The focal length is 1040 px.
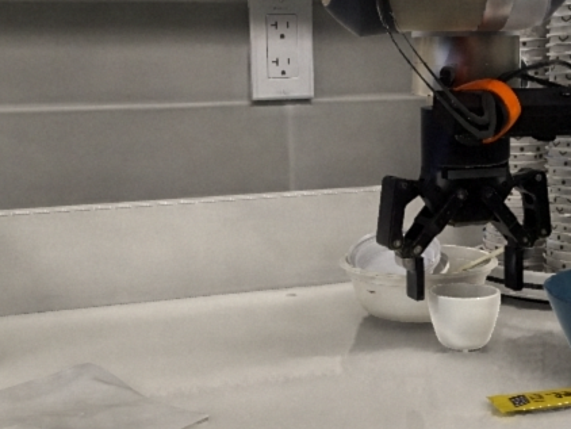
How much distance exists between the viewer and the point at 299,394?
789 mm

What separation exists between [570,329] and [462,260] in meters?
0.26

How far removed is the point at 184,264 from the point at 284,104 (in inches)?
8.03

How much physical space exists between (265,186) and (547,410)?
18.99 inches

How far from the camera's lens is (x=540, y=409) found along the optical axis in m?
0.73

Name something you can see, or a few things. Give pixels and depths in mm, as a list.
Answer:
- paper napkin (106, 413): 745 mm
- white small cup (468, 329): 867 mm

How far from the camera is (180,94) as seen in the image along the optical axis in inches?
43.02

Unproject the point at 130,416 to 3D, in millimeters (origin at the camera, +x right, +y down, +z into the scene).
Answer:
(-110, 143, 742)

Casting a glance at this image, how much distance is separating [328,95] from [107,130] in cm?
24.4

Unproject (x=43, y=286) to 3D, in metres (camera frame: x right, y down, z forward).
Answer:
(-0.243, 0.072, 1.059)

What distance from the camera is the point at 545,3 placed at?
725 mm

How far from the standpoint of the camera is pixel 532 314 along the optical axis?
100.2cm

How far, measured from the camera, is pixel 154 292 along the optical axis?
1096mm

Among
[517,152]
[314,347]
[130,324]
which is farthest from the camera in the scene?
[517,152]

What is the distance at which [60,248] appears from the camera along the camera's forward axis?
105.9cm

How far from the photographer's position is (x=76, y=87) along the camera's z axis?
105.9 cm

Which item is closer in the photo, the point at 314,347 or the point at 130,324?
the point at 314,347

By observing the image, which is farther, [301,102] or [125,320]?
[301,102]
